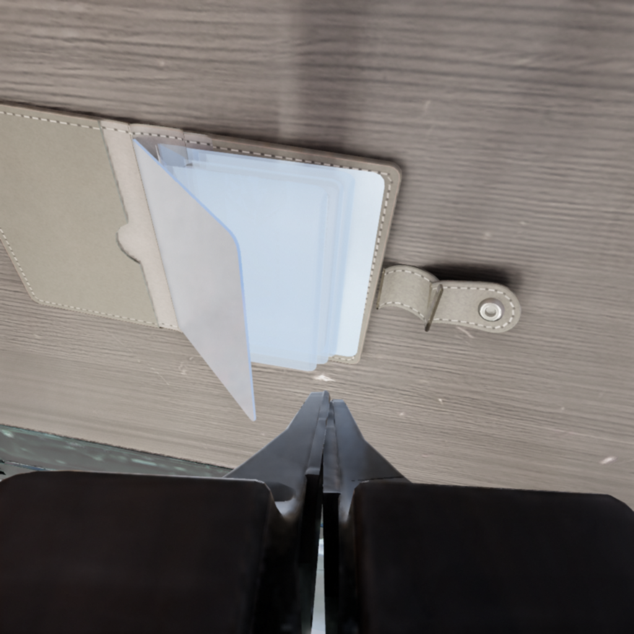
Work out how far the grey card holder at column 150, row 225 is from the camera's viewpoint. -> 18.9 centimetres
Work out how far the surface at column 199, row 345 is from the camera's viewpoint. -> 21.4 centimetres
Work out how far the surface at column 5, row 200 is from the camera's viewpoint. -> 19.4 centimetres
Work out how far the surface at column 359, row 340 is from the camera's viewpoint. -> 21.5 centimetres
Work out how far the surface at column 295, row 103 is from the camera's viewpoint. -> 14.7 centimetres
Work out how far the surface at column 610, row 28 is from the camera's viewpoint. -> 12.0 centimetres
